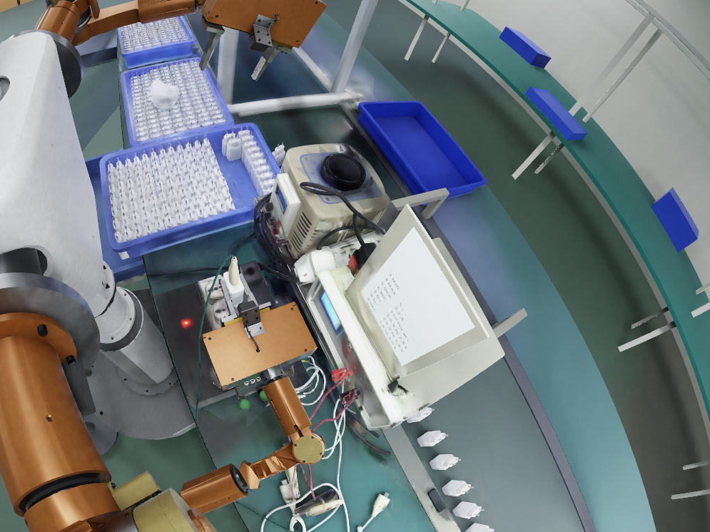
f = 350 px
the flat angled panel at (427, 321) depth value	17.0in
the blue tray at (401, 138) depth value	50.6in
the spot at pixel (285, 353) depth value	19.4in
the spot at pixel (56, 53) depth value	9.5in
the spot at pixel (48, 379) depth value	6.5in
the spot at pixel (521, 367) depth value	38.0in
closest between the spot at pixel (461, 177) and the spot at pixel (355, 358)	the spot at pixel (355, 358)
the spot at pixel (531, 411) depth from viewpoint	35.6in
